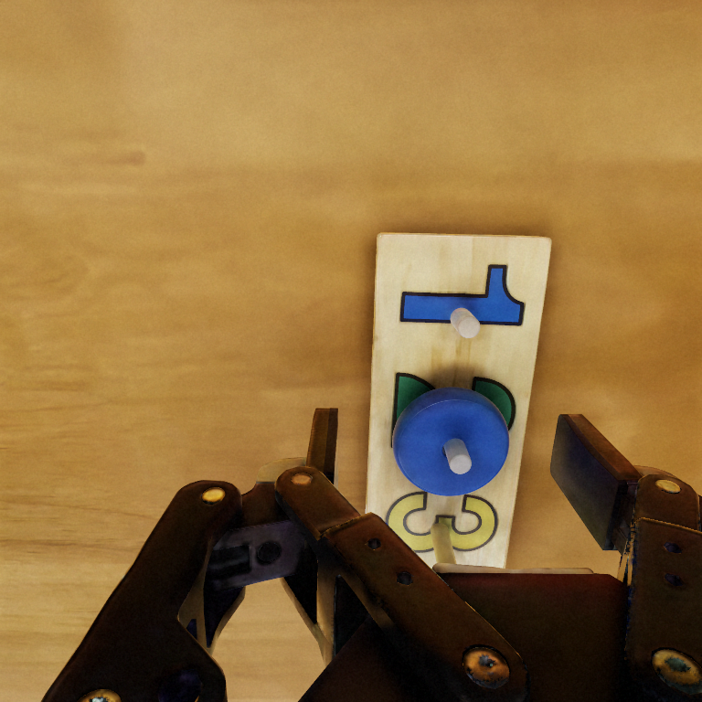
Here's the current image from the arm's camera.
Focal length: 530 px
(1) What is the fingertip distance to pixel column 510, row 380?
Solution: 29 mm
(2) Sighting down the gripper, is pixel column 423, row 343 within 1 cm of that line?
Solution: Nope
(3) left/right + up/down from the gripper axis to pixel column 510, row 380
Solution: Right 24 mm; up 13 mm
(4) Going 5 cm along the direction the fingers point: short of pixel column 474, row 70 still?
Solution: Nope
